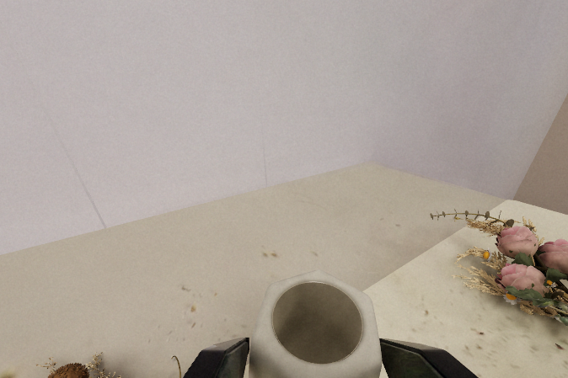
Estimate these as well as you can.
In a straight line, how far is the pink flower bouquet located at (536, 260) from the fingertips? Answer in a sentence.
Distance is 332 mm.
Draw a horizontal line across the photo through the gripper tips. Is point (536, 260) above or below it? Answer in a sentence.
Point (536, 260) appears above the gripper tips in the photo.
